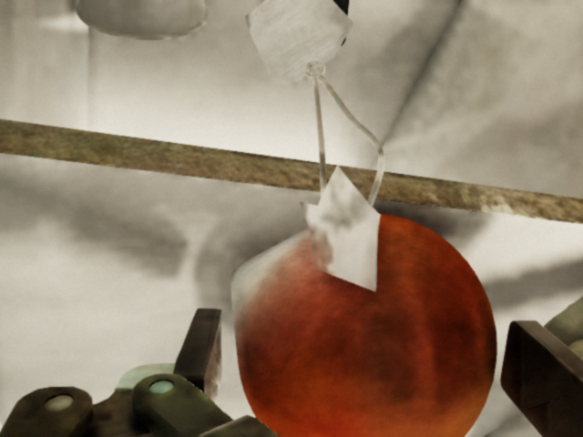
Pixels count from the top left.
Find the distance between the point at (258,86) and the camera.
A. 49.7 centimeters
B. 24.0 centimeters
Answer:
A
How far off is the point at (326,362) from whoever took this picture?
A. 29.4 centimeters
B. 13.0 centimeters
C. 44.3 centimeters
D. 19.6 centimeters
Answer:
B
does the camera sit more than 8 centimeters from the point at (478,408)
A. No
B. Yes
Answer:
B
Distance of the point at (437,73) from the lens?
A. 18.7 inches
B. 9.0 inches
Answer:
A
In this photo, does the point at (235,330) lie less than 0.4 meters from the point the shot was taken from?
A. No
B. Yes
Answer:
B
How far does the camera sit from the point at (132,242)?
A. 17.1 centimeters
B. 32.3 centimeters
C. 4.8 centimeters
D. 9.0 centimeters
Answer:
A
